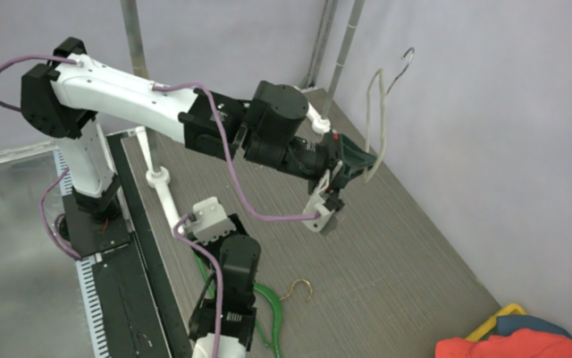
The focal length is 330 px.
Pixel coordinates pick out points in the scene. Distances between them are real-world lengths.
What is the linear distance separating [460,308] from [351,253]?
0.29 m

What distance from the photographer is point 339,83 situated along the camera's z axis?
1.12 m

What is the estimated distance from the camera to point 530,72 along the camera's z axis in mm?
606

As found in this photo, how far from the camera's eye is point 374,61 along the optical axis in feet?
3.09

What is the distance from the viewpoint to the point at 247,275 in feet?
1.44

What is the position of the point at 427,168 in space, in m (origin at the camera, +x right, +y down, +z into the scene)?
(0.389, -0.028, 0.897)

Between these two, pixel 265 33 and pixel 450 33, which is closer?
pixel 450 33

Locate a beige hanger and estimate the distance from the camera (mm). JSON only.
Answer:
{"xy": [382, 118], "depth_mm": 516}

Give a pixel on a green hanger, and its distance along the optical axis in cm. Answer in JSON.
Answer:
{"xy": [262, 288], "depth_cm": 76.0}

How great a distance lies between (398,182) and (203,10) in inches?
29.05

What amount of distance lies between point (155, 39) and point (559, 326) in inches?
46.05

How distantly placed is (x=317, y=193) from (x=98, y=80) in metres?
0.32

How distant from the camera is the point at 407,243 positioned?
892 millimetres

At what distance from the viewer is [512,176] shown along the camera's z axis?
697 mm

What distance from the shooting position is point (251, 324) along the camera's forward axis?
17.97 inches

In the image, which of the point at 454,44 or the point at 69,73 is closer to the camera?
the point at 69,73

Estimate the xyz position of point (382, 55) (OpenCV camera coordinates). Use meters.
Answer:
(0.268, -0.343, 0.912)

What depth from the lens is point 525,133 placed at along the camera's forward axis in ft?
2.12

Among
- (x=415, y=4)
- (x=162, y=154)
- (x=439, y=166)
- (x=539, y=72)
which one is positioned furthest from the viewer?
(x=162, y=154)
